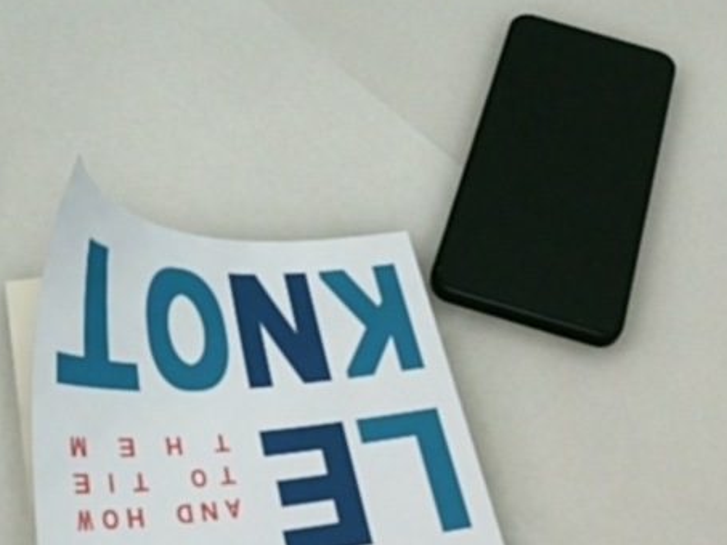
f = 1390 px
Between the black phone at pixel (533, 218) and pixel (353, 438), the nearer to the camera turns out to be pixel (353, 438).
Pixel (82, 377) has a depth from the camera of 17 inches.
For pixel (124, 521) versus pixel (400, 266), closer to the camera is pixel (124, 521).
